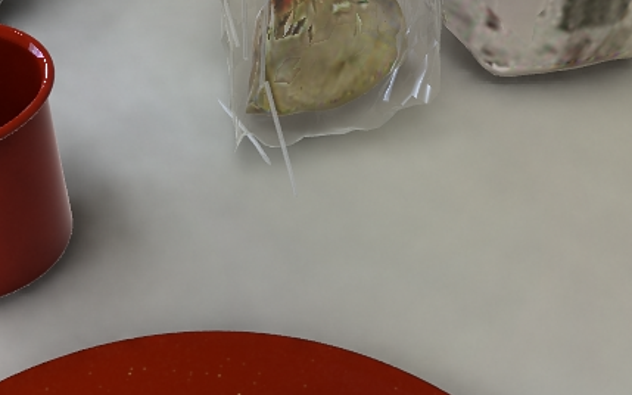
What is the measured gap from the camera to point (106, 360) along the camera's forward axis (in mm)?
301

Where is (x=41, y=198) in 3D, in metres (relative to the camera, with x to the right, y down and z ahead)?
(-0.106, 0.000, 0.340)

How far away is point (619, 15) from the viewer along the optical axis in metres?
0.44

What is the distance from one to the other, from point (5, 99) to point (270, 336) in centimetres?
16.1

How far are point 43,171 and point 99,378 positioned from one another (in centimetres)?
8.7

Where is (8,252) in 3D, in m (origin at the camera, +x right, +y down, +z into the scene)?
(-0.119, 0.021, 0.337)

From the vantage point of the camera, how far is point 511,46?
452mm

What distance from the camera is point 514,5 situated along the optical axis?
43.8 cm

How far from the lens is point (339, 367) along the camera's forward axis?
0.985 feet

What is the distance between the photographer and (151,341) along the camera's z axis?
1.005 feet

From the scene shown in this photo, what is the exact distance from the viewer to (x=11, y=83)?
1.201 feet

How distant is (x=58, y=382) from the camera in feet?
0.96

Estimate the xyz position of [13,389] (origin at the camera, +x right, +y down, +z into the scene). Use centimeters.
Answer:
(-10.2, 6.5, 29.1)

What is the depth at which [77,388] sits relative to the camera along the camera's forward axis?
0.29 m
